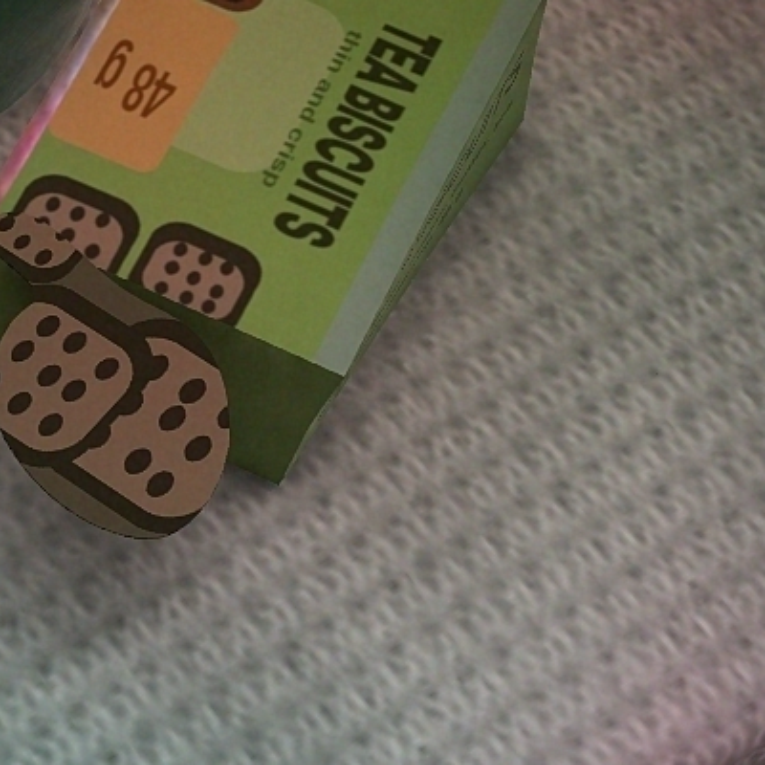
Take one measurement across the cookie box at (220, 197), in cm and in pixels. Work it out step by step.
True size ≈ 7.6 cm
Endpoints: (51, 85), (391, 311)
Size in the image = sqrt((391 - 51)^2 + (311 - 85)^2) = 408 px
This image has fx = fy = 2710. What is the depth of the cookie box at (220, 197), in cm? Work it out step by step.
Depth = focal length * true size / size in the image = 2710 * 7.6 / 408 = 50.5 cm
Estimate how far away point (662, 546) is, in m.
0.505
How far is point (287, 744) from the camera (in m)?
0.483
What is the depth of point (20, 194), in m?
0.495
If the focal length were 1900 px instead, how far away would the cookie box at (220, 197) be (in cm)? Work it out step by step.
Depth = focal length * true size / size in the image = 1900 * 7.6 / 408 = 35.4 cm
